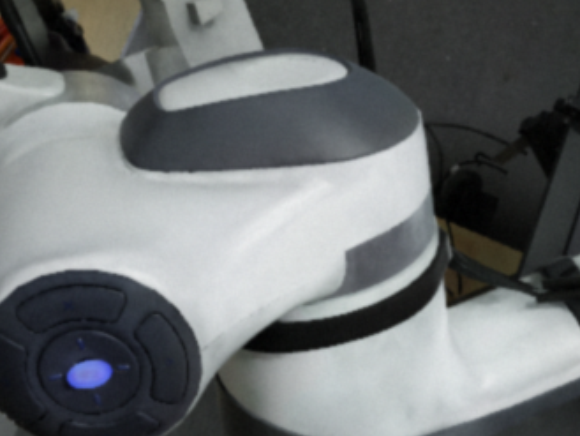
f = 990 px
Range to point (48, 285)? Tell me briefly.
The distance from the camera to point (48, 285) is 293 mm.

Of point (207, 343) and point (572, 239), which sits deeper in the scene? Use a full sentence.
Between point (207, 343) and point (572, 239), the object deeper in the scene is point (572, 239).

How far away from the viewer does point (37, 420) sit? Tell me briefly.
The camera's distance to point (37, 420) comes out to 319 mm.

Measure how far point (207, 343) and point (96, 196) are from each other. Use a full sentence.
Taking depth into account, point (207, 343) and point (96, 196) are 60 mm apart.

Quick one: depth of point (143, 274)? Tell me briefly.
Along the camera's viewing axis, point (143, 274) is 295 mm out.

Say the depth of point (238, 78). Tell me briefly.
Along the camera's viewing axis, point (238, 78) is 357 mm out.

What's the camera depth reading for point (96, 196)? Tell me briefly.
Point (96, 196) sits 321 mm from the camera.

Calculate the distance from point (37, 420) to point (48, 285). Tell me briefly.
The Euclidean distance from point (37, 420) to point (48, 285) measures 53 mm.

